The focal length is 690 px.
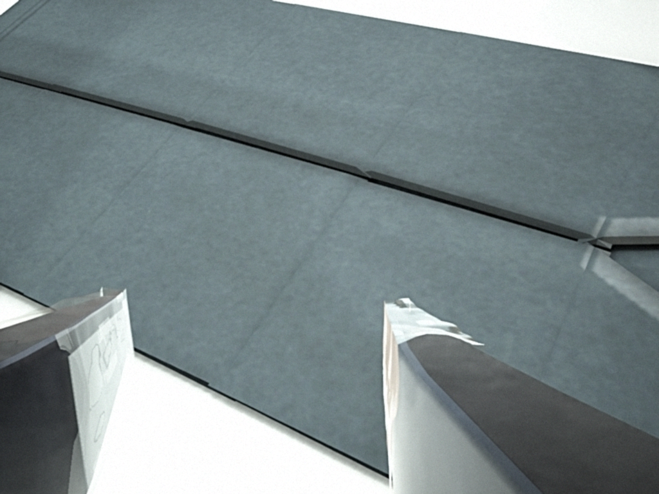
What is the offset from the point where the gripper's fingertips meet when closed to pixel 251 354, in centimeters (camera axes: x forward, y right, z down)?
(10.5, -1.2, 1.7)

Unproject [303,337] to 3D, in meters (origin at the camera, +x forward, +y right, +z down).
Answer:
(0.191, -0.007, 0.025)

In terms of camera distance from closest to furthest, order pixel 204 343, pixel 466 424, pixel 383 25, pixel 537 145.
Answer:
pixel 466 424 < pixel 204 343 < pixel 537 145 < pixel 383 25

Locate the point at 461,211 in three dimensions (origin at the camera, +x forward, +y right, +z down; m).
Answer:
(0.208, 0.040, -0.011)

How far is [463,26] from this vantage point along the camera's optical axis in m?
0.283

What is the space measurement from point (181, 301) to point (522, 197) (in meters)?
0.107

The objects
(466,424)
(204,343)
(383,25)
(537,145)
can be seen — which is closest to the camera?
(466,424)

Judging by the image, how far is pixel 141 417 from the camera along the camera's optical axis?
0.640ft

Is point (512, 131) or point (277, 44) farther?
point (277, 44)

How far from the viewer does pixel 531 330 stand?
0.589 ft

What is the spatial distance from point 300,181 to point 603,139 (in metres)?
0.097

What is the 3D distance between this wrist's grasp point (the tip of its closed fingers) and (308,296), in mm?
114

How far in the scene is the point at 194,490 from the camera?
7.04 inches

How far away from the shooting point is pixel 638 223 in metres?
0.194

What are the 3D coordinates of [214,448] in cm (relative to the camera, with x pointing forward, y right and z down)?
(18.5, -3.1, 5.4)

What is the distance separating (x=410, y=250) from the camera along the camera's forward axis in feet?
0.666

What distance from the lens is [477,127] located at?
9.08 inches

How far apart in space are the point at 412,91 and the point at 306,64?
0.047 m

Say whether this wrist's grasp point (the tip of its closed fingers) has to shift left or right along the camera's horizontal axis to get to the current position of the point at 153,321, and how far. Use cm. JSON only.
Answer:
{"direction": "left", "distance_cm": 4.2}

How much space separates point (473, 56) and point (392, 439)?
0.207 meters

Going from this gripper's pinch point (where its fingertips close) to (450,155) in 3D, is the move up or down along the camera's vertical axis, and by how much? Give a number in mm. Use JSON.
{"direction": "up", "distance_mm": 42}

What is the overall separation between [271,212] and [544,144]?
9.0 cm

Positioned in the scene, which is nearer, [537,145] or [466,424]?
[466,424]

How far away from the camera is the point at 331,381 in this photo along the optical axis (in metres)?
0.181

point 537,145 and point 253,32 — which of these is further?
point 253,32

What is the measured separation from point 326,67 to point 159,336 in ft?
0.411

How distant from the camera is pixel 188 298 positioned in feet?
0.680
